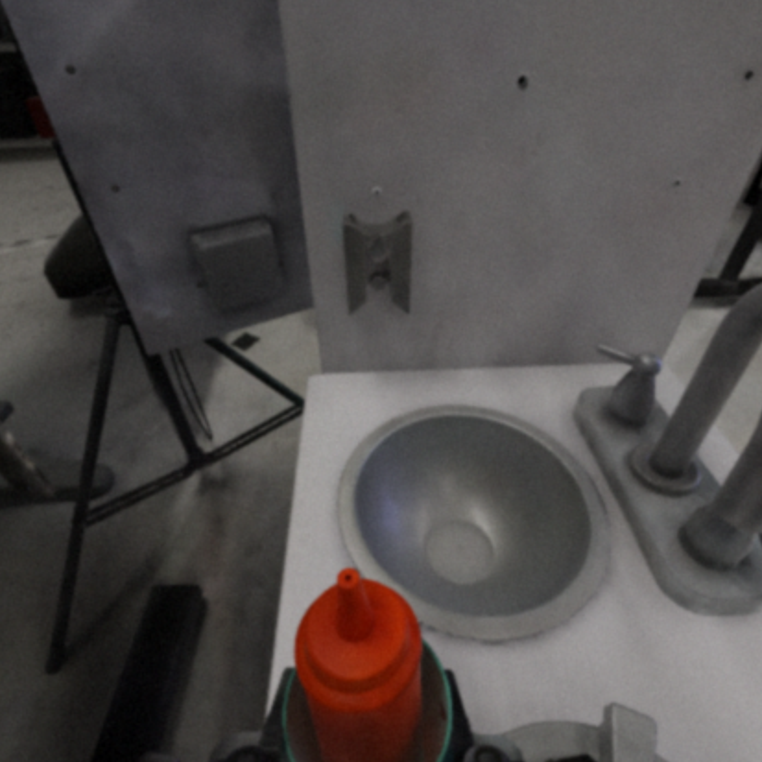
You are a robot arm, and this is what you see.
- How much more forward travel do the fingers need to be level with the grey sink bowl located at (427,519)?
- 18.9 cm from the fingertips.
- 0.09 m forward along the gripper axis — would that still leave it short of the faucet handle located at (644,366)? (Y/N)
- Y.
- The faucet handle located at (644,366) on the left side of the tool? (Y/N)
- N.
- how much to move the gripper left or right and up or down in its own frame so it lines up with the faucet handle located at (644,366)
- Move the gripper 17.4 cm right and 11.8 cm up.
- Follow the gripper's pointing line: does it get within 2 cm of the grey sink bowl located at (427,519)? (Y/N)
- N.
